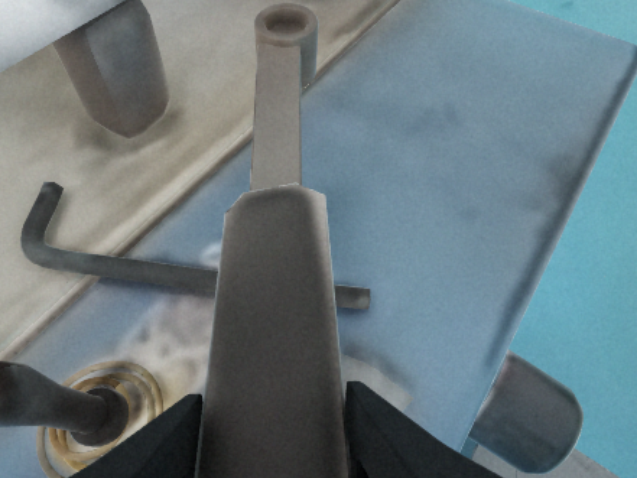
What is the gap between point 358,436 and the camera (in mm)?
72

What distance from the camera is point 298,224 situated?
0.333ft

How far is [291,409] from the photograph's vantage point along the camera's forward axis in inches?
3.26

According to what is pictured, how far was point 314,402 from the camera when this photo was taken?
8.4 centimetres

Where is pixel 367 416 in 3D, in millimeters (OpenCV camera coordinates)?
(7, 27, 66)

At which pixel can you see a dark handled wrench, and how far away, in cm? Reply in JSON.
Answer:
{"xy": [296, 357], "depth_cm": 8.7}

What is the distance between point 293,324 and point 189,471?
3.3 centimetres

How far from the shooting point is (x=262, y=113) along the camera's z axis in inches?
4.70

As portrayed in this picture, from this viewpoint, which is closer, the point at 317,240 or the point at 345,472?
the point at 345,472

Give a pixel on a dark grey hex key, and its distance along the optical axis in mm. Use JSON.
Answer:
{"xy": [48, 260], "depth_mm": 178}

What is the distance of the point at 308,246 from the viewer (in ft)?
0.325

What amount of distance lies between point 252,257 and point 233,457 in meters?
0.040

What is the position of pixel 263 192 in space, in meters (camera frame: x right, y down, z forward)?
(-0.014, -0.011, 0.105)

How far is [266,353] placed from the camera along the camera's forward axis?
0.287 ft

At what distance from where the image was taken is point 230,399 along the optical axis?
0.083 metres

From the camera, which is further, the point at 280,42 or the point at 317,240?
the point at 280,42

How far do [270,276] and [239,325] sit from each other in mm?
13
